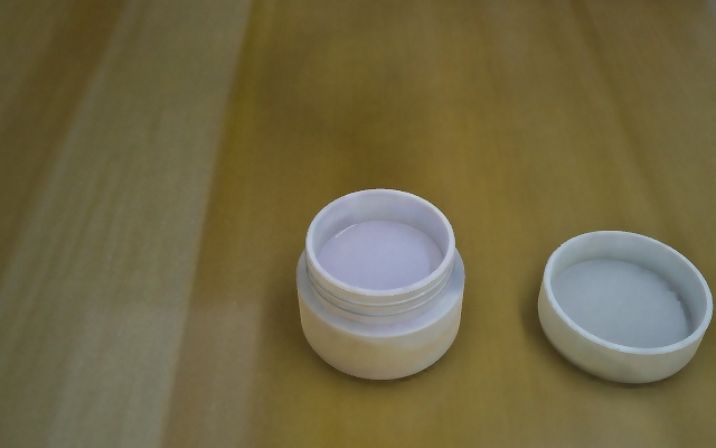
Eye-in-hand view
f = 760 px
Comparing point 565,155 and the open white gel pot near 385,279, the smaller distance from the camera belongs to the open white gel pot near 385,279.
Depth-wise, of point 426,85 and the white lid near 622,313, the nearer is the white lid near 622,313.
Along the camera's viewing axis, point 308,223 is 7.3 inches out.
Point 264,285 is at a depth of 6.7 inches.
